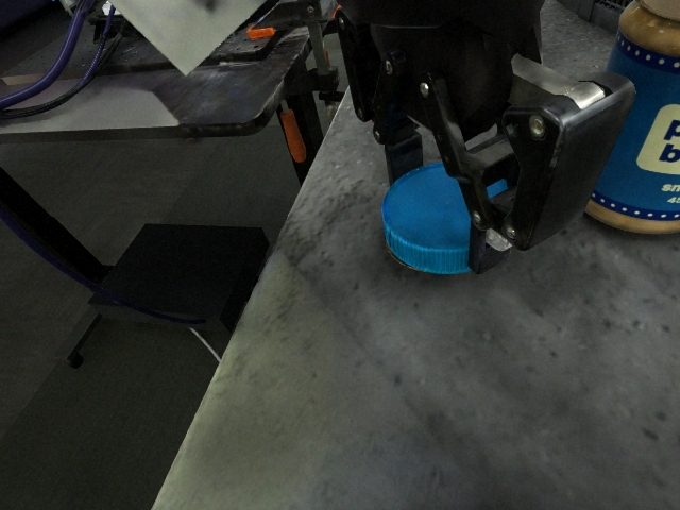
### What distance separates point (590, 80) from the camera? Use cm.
It's about 11.1 cm away.

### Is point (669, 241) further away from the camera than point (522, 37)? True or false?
True

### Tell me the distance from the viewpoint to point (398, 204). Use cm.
22.2 cm, roughly.

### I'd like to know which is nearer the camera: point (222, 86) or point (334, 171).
Point (334, 171), by the look of it.

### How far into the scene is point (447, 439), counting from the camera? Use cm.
Depth: 16.9 cm.

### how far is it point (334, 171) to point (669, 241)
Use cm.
approx 21.8 cm

